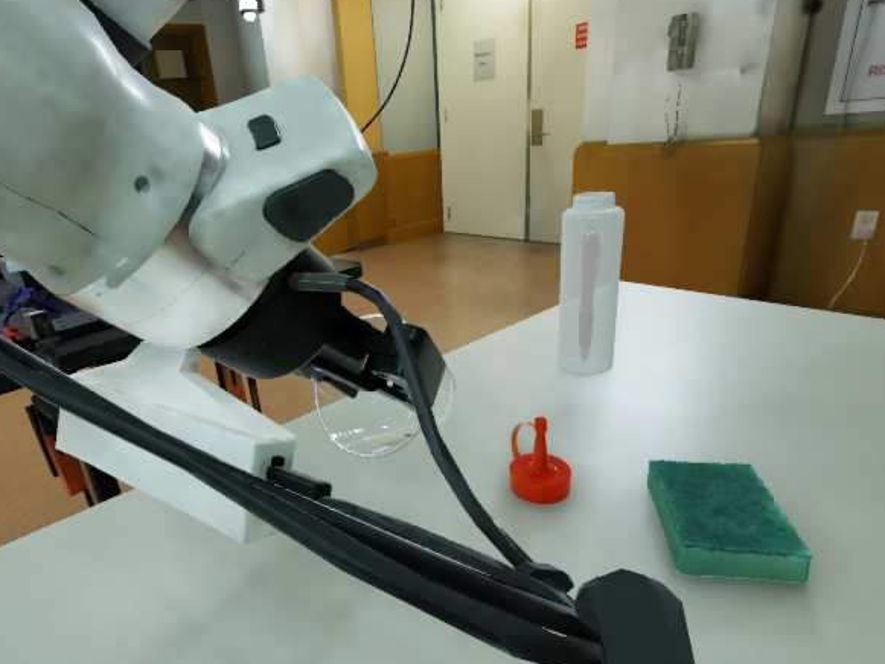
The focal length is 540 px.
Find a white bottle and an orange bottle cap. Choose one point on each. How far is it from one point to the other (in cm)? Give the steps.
White bottle: at (584, 331), depth ≈ 50.8 cm
Orange bottle cap: at (535, 468), depth ≈ 36.7 cm
Difference in the image plane ≈ 13.3 cm
Depth difference = 50.8 − 36.7 = 14.1 cm
Straight-line distance = √(difference in the image plane² + depth difference²) = √(13.3² + 14.1²) = 19.4 cm
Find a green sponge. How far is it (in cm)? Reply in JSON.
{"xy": [727, 503], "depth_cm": 31.4}
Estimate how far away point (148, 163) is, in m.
0.171
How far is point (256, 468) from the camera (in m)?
0.182
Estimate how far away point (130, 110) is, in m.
0.167
